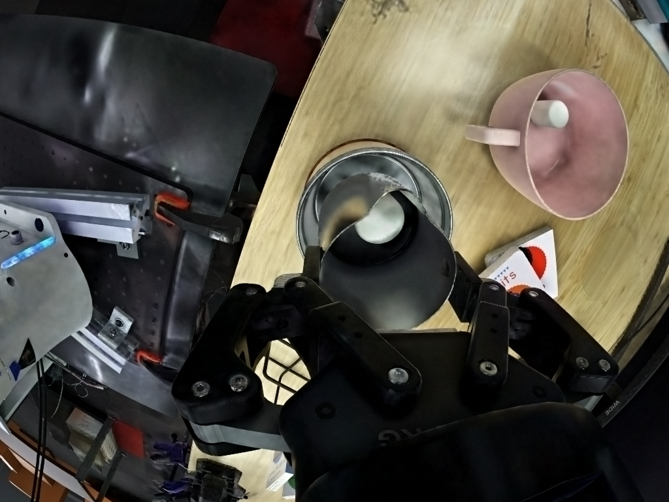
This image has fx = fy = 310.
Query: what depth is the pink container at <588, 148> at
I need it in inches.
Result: About 9.1 inches.
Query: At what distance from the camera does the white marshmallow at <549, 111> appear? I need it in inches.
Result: About 8.6 inches.
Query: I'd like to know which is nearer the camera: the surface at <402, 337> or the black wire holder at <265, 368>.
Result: The surface at <402, 337>.
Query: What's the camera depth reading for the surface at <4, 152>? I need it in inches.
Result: About 10.2 inches.
